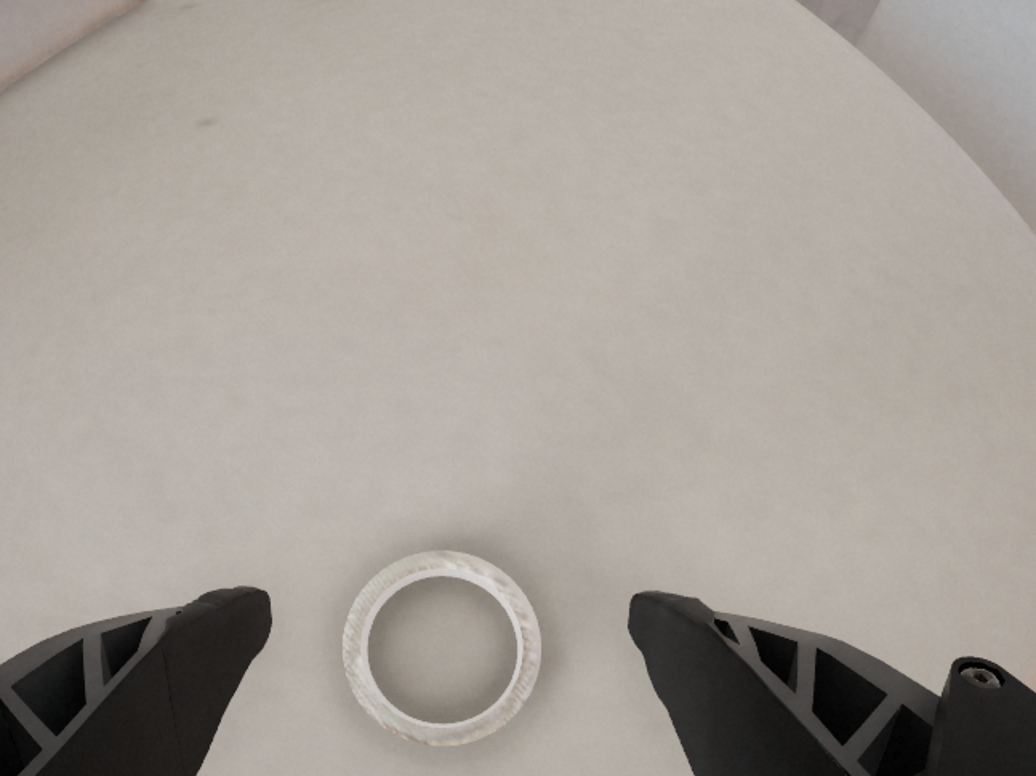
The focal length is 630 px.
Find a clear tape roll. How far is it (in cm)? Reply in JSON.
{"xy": [468, 572], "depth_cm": 14.4}
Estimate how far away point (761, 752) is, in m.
0.064
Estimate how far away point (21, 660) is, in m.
0.065
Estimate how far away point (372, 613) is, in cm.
14.5
